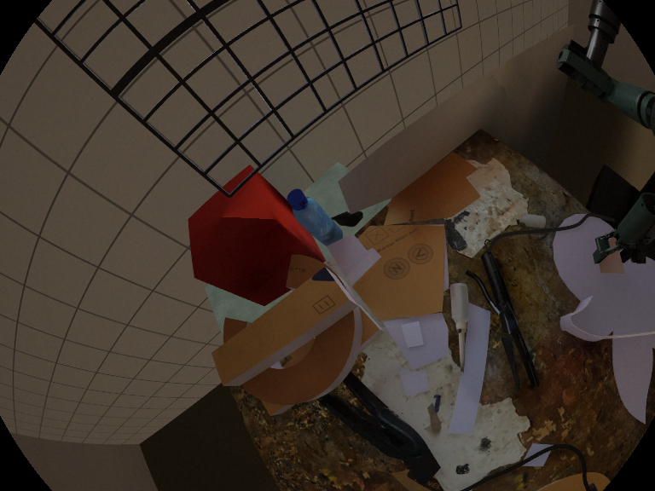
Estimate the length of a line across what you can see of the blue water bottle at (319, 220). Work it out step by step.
Actual size ≈ 6.2 cm
Endpoints: (308, 231), (327, 214)
Size in the image = √((327 − 308)² + (231 − 214)²) = 25 px
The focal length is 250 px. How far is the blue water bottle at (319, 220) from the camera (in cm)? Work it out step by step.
Distance = focal length × actual size ÷ size in the image = 250 × 6.2 ÷ 25 = 62.0 cm
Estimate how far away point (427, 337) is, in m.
0.45
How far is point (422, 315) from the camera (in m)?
0.47
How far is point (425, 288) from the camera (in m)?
0.49
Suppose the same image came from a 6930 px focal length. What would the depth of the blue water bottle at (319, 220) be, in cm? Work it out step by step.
Distance = focal length × actual size ÷ size in the image = 6930 × 6.2 ÷ 25 = 1718.6 cm
